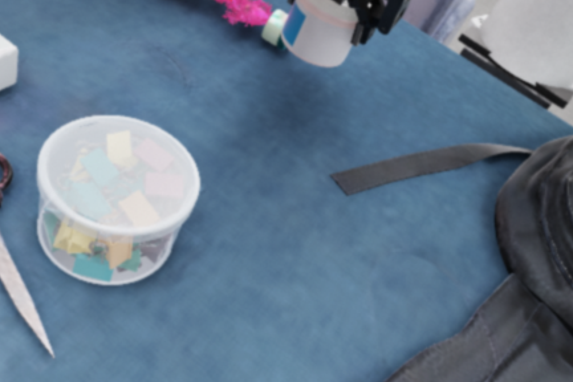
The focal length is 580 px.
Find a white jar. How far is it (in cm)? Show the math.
Position in the image: (318, 45)
Opposite edges: (288, 16), (348, 52)
Span in pixels = sqrt((348 - 288)**2 + (52 - 16)**2) = 70 px
Real span ~ 6.9 cm
Depth = focal length * real span / span in pixels = 580 * 6.9 / 70 = 57.2 cm
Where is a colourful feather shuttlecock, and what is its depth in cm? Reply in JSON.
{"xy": [279, 21], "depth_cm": 62.7}
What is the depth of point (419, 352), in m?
0.426
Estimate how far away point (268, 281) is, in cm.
42.5
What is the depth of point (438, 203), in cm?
55.4
